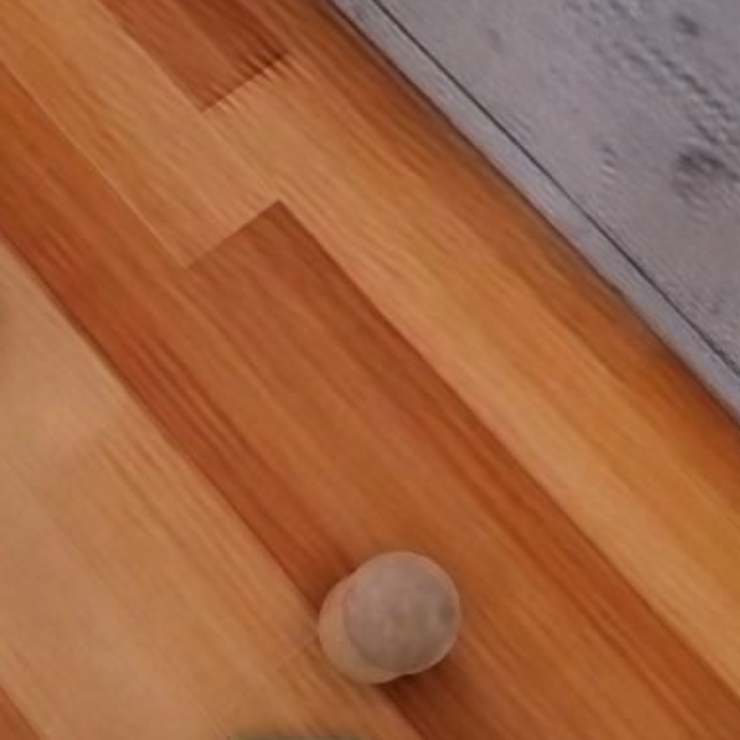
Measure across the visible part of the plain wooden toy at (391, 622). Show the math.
Actual span ≈ 2.0 cm
Endpoints: (356, 569), (423, 670)
Apparent span = sqrt((423 - 356)^2 + (670 - 569)^2) = 121 px
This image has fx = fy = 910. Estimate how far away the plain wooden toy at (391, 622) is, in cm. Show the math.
Distance from the camera = focal length * actual span / apparent span = 910 * 2.0 / 121 = 15.0 cm
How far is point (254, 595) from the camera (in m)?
0.204
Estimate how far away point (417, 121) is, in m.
0.240
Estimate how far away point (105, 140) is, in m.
0.232
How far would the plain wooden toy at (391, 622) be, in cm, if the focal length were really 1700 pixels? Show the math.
Distance from the camera = focal length * actual span / apparent span = 1700 * 2.0 / 121 = 28.1 cm
